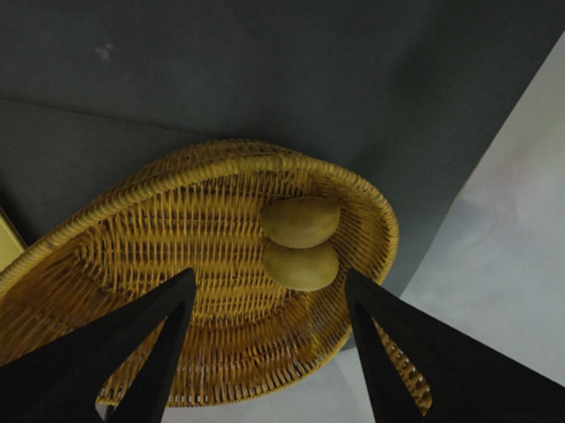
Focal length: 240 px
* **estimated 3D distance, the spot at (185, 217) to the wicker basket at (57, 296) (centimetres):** 11
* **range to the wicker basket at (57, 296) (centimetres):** 17
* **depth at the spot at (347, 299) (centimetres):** 11
